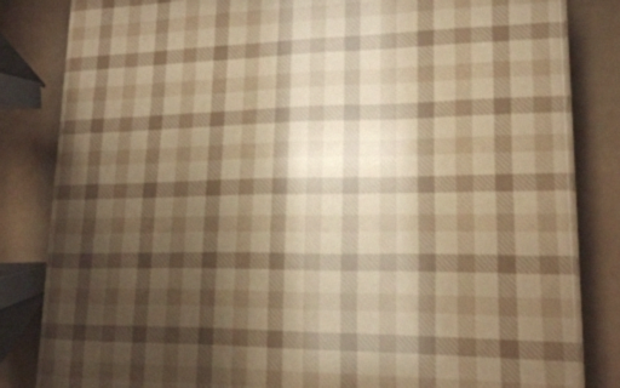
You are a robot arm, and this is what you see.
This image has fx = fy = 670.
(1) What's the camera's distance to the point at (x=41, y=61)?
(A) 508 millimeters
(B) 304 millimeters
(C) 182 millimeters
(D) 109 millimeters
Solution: C
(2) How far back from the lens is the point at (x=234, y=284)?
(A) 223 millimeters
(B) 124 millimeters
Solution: B
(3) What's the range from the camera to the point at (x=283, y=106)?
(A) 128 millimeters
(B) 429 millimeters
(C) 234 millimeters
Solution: A
